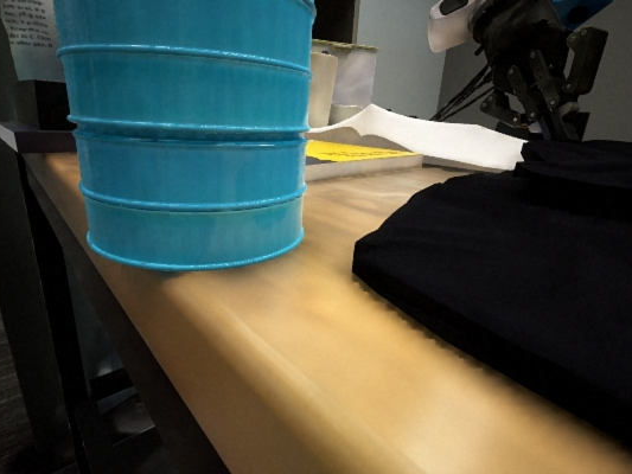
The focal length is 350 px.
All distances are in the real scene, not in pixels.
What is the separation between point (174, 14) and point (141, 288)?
0.08 m

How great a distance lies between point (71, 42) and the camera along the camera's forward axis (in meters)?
0.08

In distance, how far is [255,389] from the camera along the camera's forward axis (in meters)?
0.06

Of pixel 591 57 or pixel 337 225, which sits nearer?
pixel 337 225

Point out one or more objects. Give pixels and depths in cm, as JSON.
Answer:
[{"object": "blue cup", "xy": [191, 87], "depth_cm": 7.8}]

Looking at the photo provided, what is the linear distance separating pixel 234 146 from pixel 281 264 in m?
0.04

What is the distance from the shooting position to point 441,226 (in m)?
0.12

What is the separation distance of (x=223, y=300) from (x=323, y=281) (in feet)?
0.09

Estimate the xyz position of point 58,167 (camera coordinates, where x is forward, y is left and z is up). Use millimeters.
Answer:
(227, 173, 47)

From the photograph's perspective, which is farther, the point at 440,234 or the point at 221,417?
the point at 440,234

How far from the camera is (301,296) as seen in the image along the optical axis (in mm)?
85

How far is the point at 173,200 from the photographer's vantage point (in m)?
0.09

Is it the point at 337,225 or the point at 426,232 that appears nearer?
the point at 426,232

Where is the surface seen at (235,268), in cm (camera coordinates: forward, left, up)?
(9.7, 2.3, -0.9)

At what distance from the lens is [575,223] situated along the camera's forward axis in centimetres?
13.5

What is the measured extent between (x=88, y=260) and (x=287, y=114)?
0.744ft

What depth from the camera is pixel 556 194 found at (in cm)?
18.7

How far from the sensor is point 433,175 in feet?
0.94
